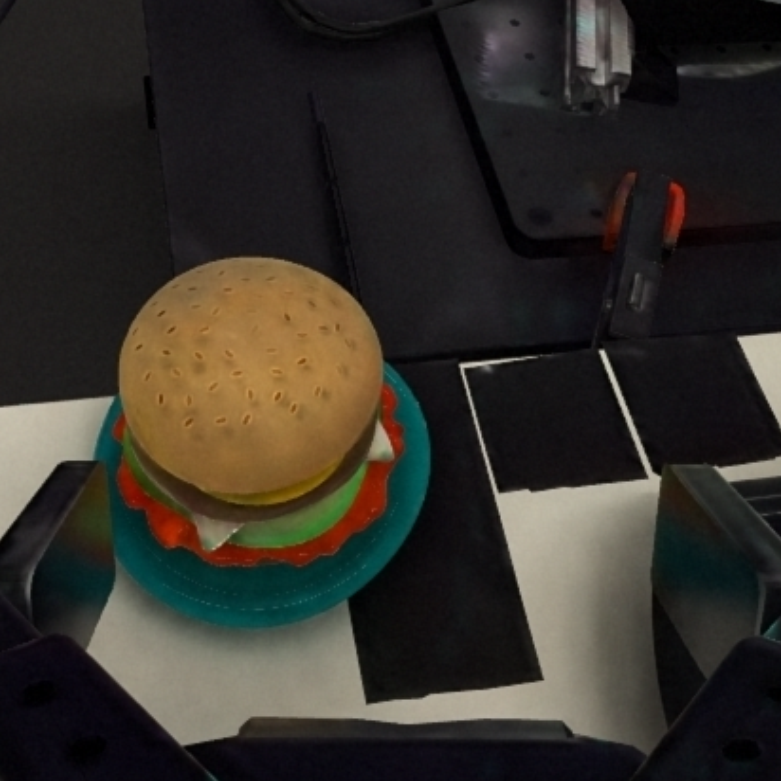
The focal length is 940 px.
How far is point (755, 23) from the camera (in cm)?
42.8
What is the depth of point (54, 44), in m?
1.526
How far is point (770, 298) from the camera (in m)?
0.400
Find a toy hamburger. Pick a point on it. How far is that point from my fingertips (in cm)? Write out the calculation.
Where the fingertips would meet: pixel (379, 482), depth ≈ 15.8 cm
Toy hamburger: pixel (266, 404), depth ≈ 21.4 cm
Forward = object depth − fingertip depth = 21.4 − 15.8 = 5.6 cm
Right of the fingertips ≈ -2.4 cm
Down from the fingertips ≈ -1.4 cm
Total distance = √(forward² + right² + down²) = √(5.6² + (-2.4)² + (-1.4)²) = 6.3 cm
